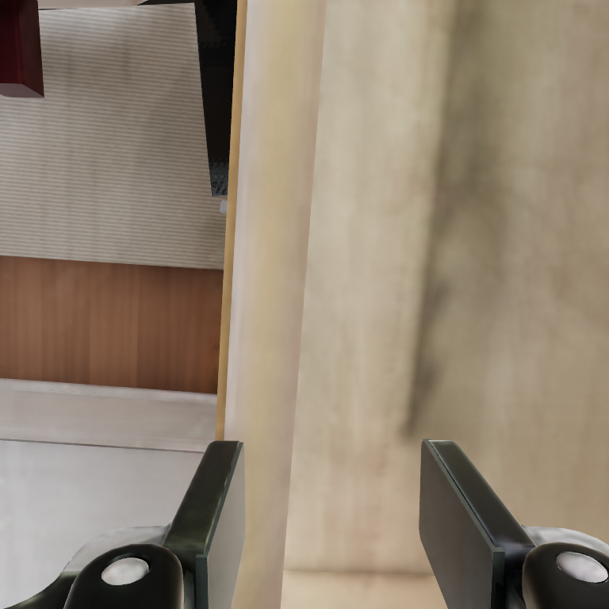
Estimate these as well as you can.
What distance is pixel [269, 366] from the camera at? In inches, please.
4.5 inches from the camera.
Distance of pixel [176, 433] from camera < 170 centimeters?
yes
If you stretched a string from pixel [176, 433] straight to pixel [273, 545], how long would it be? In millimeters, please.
The distance is about 621 millimeters.
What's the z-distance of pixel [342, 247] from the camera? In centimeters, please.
Somewhere near 28.2 centimeters.
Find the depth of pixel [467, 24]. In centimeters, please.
About 26.6 centimeters.
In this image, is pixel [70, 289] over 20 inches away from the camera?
yes
